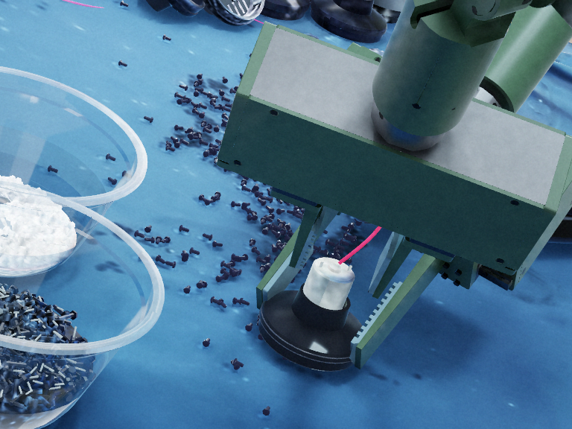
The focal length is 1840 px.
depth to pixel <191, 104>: 122 centimetres
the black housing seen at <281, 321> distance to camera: 99 centimetres
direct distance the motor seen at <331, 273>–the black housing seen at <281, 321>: 4 centimetres
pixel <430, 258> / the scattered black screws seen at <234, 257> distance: 12 centimetres
